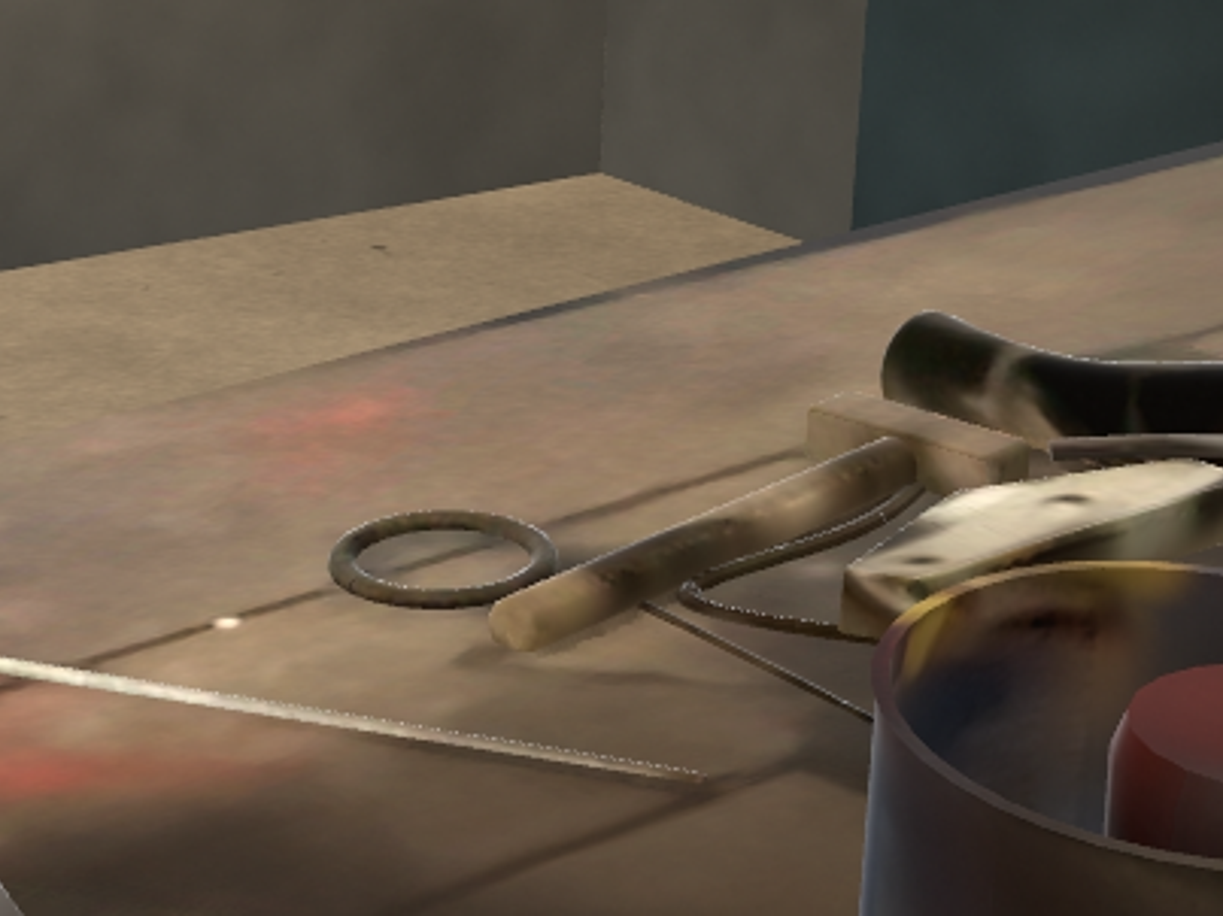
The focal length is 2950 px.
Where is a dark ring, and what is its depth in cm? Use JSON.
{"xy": [532, 574], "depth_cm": 76.7}
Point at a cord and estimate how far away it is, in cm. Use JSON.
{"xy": [799, 547], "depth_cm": 78.8}
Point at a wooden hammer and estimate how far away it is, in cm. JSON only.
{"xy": [878, 450], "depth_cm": 82.9}
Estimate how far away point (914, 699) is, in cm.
45.9
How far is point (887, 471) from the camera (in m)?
0.826
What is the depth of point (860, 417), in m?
0.848
